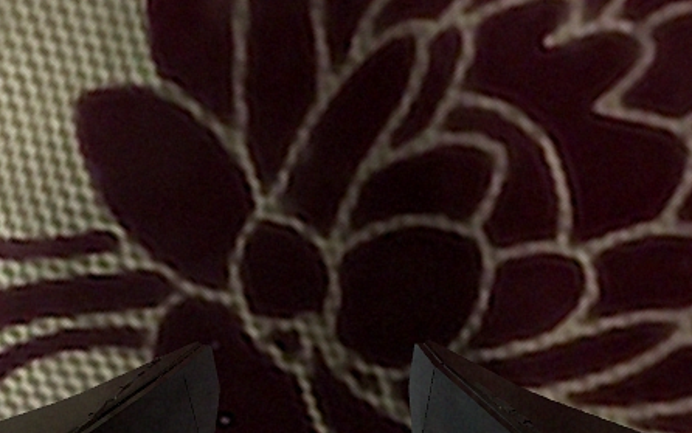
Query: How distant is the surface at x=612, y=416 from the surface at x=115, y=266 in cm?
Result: Estimated: 9.5 centimeters.
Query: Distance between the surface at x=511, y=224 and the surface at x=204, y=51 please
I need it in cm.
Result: Looks like 6.4 centimeters.
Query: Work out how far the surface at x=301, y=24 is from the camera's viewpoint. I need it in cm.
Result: The depth is 11.9 centimeters.
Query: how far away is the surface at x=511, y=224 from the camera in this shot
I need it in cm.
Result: About 12.4 centimeters from the camera.
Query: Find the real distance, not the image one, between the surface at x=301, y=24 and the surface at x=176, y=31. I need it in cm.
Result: Straight line: 2.2 centimeters.
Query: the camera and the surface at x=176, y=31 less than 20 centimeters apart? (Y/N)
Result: Y
